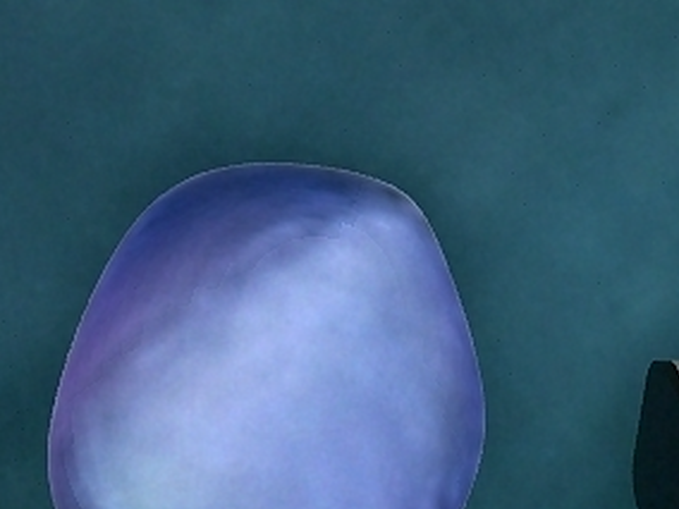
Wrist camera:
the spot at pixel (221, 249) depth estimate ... 158 mm
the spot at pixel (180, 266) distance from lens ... 158 mm
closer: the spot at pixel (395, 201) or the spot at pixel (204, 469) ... The spot at pixel (204, 469)
